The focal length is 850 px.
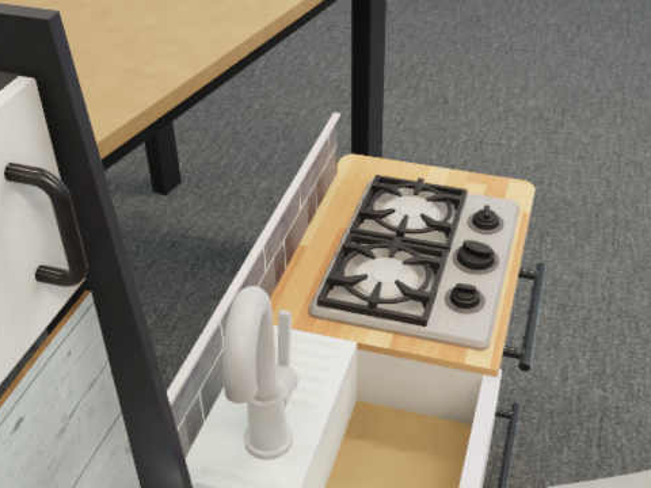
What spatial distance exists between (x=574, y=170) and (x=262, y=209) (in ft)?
2.656

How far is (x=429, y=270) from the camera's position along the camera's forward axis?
3.382 ft

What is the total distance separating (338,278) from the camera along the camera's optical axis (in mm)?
1014

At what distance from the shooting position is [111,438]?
60.2 centimetres

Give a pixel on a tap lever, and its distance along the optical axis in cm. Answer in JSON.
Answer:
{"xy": [284, 339], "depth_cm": 85.4}

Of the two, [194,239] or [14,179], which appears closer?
[14,179]

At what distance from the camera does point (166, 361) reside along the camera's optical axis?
1681 millimetres

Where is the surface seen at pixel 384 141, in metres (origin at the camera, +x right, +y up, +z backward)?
(0.160, 0.277, -2.304)

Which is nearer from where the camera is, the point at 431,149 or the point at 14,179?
the point at 14,179

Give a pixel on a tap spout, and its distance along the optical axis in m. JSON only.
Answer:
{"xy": [251, 307], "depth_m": 0.697}

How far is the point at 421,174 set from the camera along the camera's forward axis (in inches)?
48.83

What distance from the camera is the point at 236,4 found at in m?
1.249

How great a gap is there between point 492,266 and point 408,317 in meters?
0.149

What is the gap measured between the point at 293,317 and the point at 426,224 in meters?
0.224

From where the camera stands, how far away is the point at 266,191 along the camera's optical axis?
83.74 inches

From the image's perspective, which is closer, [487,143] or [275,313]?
[275,313]

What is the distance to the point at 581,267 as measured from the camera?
187.7 cm

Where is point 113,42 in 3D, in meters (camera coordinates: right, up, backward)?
(-0.283, 0.269, -1.154)

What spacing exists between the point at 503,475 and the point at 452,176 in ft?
1.447

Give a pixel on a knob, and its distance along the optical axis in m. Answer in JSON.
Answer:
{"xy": [472, 255], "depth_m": 1.054}
